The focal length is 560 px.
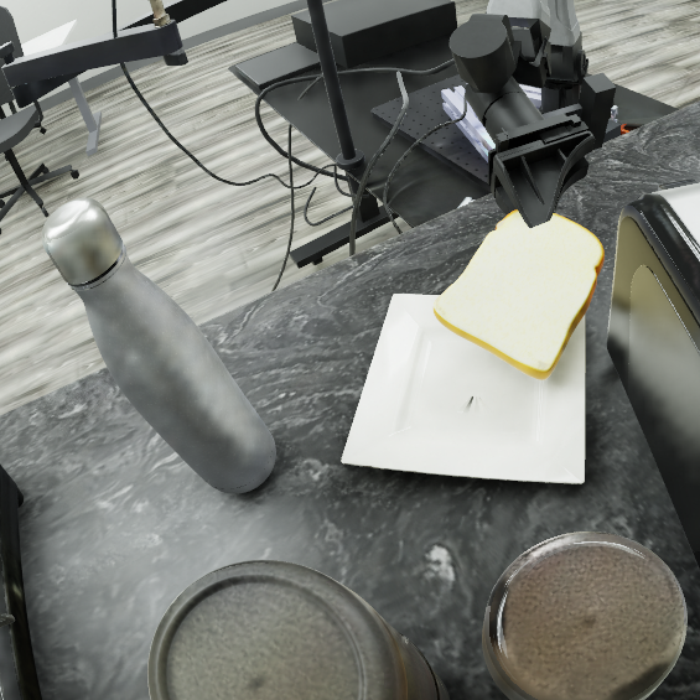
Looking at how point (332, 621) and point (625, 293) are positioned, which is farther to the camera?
point (625, 293)

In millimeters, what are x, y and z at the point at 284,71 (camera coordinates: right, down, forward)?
(-192, -690, 1291)

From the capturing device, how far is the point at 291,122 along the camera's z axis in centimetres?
111.4

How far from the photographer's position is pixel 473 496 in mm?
405

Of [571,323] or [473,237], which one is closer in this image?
[571,323]

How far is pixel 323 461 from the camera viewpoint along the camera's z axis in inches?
18.04

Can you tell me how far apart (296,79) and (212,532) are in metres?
1.120

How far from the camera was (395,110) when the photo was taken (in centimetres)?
102.3

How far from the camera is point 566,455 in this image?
0.386 m

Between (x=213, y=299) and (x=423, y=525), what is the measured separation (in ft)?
5.586

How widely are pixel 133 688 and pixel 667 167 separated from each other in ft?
2.520

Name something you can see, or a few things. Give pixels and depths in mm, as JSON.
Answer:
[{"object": "lidded cylinder", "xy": [581, 601], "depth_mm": 184}]

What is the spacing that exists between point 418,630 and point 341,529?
97 millimetres

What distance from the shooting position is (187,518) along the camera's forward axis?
0.453m

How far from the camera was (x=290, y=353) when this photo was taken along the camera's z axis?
0.542 meters

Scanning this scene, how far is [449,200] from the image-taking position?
0.818 metres

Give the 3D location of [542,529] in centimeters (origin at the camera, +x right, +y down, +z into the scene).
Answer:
(12.8, 13.4, 37.3)

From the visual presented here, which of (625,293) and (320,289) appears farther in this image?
(320,289)
